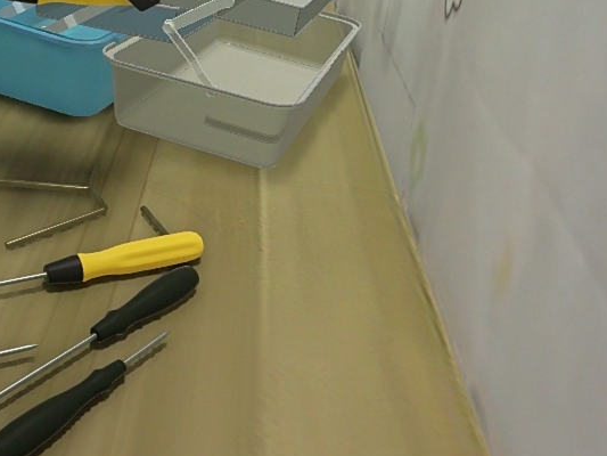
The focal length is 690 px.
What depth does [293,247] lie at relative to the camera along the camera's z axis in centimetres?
46.8

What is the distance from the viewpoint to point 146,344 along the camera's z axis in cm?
35.5

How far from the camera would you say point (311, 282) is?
440 millimetres

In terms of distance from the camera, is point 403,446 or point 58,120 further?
point 58,120

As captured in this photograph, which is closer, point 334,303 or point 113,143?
point 334,303

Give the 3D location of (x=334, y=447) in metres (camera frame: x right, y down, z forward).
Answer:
(0.015, 0.106, 0.333)

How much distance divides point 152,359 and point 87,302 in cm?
5.6

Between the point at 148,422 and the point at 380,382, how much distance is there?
126mm

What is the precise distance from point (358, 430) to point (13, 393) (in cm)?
16.6

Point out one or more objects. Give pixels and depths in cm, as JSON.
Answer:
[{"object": "black screwdriver", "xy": [2, 449], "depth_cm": 28.4}]

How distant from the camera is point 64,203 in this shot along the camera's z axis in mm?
461

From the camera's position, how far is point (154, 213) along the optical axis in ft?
1.545

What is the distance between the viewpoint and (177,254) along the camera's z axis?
0.420 m

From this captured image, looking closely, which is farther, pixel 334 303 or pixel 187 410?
pixel 334 303

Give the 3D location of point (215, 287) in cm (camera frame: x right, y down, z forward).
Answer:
(-5.3, 3.6, 41.7)

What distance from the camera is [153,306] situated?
37.8 centimetres

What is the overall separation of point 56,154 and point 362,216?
0.758 feet

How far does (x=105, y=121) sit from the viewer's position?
0.569 meters
